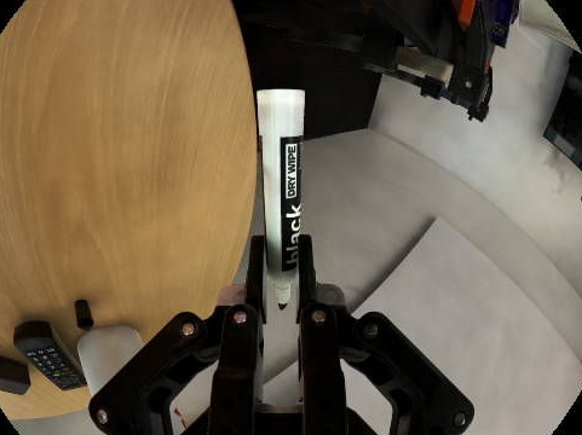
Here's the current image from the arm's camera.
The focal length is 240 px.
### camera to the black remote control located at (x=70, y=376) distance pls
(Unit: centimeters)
14cm

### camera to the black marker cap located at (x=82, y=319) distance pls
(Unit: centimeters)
13cm

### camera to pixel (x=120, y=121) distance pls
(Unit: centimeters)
11cm

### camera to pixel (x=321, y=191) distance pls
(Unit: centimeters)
91cm

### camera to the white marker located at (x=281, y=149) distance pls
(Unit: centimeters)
8cm

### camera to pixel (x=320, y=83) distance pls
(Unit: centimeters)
106cm

